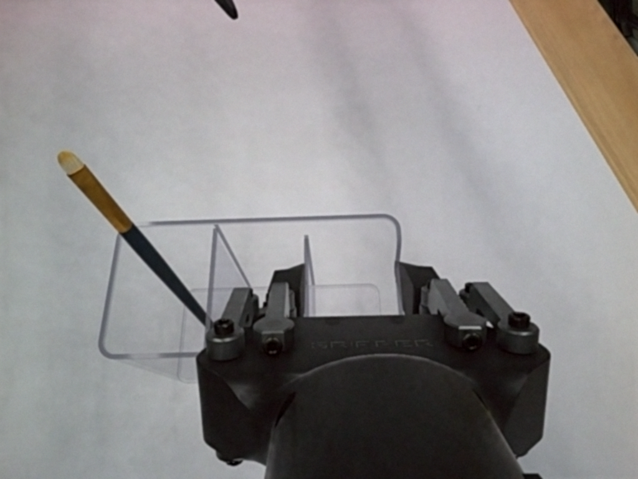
Compute the depth of the brush at (169, 278) in camera coordinates. Answer in inches. Roughly is fine. Answer in JSON. Answer: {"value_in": 9}
Let me check the distance from the brush at (169, 278) to the spot at pixel (425, 276). Answer in inches. Roughly is fine. Answer in JSON. Answer: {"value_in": 5}
Distance of the spot at pixel (425, 276) from camera < 4 in? Answer in JSON. Answer: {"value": false}
Ranking the spot at pixel (480, 458) and the spot at pixel (529, 410) by distance from the camera, which comes out farther? Answer in JSON. Answer: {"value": "spot at pixel (529, 410)"}
the depth at the spot at pixel (460, 352), in inches? Roughly is fine. Answer in JSON. Answer: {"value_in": 5}
Depth estimate for the spot at pixel (498, 463), please. Answer in inches. Roughly is fine. Answer in JSON. Answer: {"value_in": 3}
When you look at this picture and think about how far things are from the camera, which would you say is nearer, the spot at pixel (236, 426) or the spot at pixel (268, 459)? Answer in JSON. Answer: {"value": "spot at pixel (268, 459)"}
Find the real distance, not the image one, between the spot at pixel (268, 459) and the spot at pixel (236, 426). Answer in inches. Roughly is fine. Answer in JSON. Answer: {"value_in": 1}
